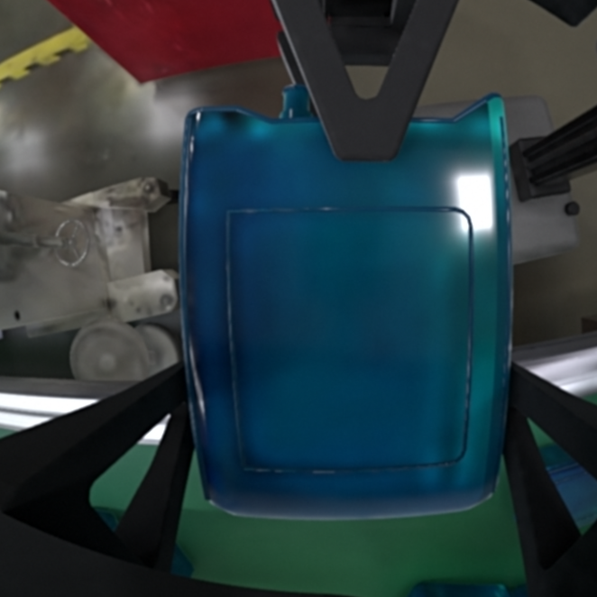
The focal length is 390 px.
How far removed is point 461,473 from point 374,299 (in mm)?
55

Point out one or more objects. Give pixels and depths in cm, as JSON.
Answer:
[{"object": "teal plastic container", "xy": [390, 417], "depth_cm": 9.6}]

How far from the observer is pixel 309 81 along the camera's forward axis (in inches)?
3.33

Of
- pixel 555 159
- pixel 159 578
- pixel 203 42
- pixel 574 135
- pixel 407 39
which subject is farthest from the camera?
pixel 203 42

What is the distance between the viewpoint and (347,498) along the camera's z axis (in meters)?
0.100

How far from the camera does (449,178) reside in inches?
3.49

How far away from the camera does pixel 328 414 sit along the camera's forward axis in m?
0.098

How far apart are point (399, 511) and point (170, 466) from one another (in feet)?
0.214

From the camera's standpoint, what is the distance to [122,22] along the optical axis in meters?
0.761

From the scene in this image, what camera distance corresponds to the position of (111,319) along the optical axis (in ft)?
3.031

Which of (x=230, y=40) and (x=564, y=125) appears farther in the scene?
(x=230, y=40)

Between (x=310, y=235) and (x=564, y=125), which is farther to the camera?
(x=564, y=125)

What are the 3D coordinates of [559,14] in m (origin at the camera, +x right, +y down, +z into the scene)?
(0.110, -0.123, 0.112)

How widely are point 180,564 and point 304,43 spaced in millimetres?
461

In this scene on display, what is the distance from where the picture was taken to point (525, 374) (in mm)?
90

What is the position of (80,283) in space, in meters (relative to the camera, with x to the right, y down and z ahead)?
(-0.578, -0.028, 0.938)

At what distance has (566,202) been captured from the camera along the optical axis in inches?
34.40

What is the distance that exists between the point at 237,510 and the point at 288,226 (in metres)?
0.083
